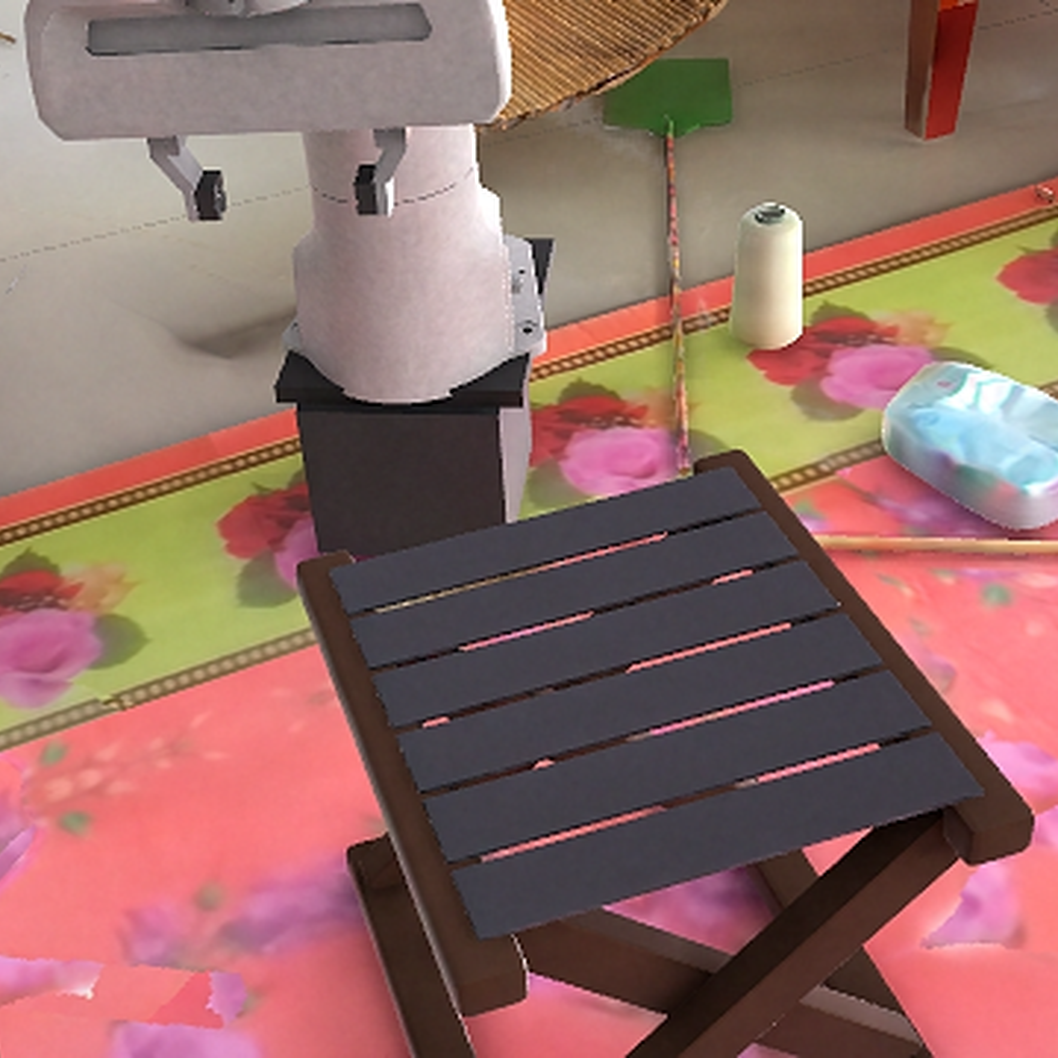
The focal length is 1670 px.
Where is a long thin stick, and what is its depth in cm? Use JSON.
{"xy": [941, 542], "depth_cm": 114.1}
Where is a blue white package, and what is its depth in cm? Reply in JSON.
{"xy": [1018, 439], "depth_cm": 116.6}
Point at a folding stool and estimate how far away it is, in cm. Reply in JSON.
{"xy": [427, 906], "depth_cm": 66.0}
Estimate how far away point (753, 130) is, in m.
1.67
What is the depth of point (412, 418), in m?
1.12
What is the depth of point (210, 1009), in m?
0.92
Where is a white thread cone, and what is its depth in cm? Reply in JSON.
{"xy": [768, 324], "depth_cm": 134.4}
